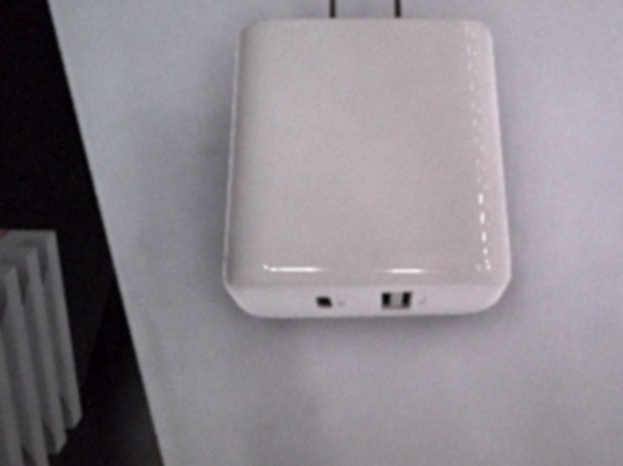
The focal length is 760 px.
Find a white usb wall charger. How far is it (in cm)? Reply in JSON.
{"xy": [371, 214], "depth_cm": 12.1}
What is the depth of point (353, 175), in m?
0.123
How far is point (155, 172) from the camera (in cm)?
15.3
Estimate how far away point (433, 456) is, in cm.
13.5
